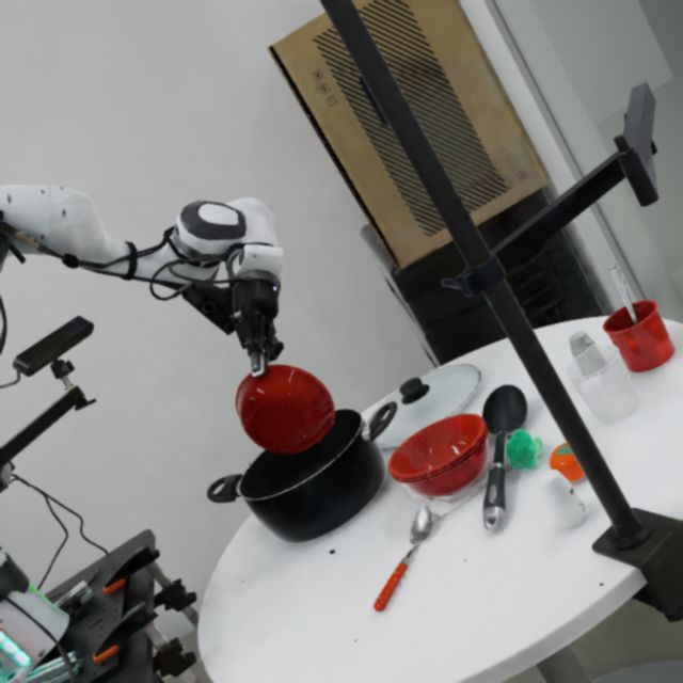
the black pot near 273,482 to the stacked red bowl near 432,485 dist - 1.4 ft
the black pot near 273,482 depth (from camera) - 5.6 ft
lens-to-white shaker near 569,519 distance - 3.9 ft
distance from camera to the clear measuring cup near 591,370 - 4.7 ft
